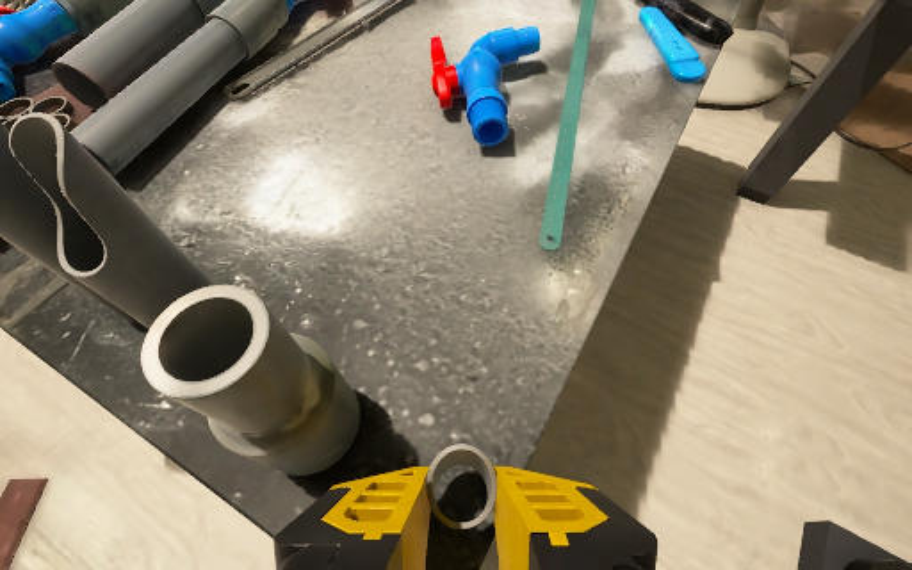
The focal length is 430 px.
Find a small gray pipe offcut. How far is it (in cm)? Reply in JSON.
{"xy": [483, 462], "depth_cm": 13.3}
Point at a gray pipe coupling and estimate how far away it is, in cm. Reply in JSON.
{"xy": [264, 394], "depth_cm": 11.1}
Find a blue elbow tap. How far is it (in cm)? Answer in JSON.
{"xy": [469, 82], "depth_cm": 26.0}
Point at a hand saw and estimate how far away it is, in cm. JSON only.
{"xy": [310, 48], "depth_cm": 30.9}
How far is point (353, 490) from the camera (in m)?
0.117
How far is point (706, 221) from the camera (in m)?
0.582
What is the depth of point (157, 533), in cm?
39.7
